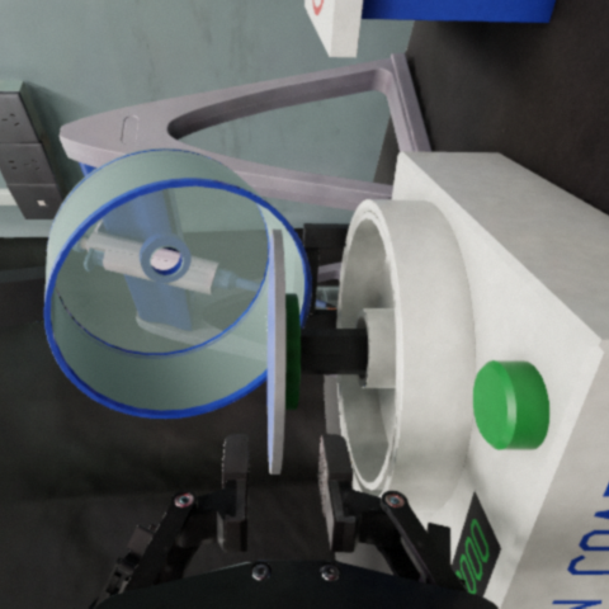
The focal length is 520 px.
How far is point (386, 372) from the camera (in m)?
0.228
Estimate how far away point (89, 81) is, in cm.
77.9
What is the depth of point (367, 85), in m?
0.436
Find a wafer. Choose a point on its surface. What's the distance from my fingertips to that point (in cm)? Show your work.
Where the fingertips would meet: at (284, 460), depth ≈ 17.2 cm
Wafer: at (277, 335), depth ≈ 18.5 cm
Forward = object depth − fingertip depth = 18.5 − 17.2 = 1.3 cm
Right of the fingertips ≈ -0.2 cm
Down from the fingertips ≈ -4.1 cm
Total distance = √(forward² + right² + down²) = √(1.3² + (-0.2)² + (-4.1)²) = 4.3 cm
